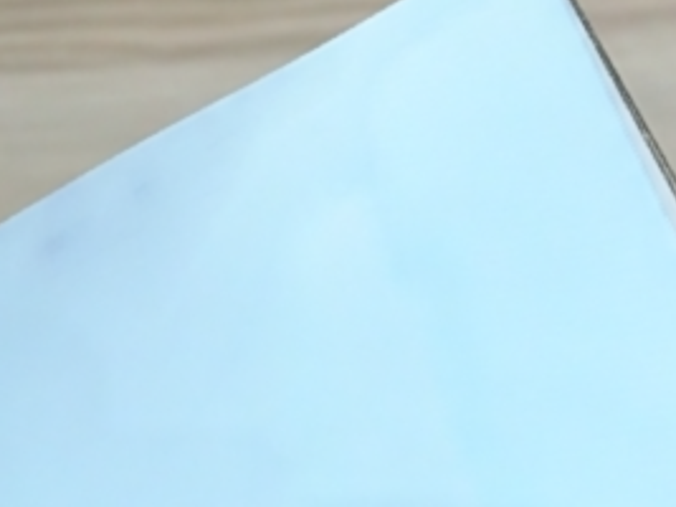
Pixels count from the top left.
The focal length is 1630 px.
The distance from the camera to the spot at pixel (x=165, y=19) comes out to 0.27 m.
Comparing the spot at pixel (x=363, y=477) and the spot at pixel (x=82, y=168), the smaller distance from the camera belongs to the spot at pixel (x=363, y=477).
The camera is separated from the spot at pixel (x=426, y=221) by 0.15 m.
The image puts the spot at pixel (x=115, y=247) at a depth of 0.16 m.
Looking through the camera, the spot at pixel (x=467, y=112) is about 0.15 m away.
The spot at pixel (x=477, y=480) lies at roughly 0.13 m from the camera.
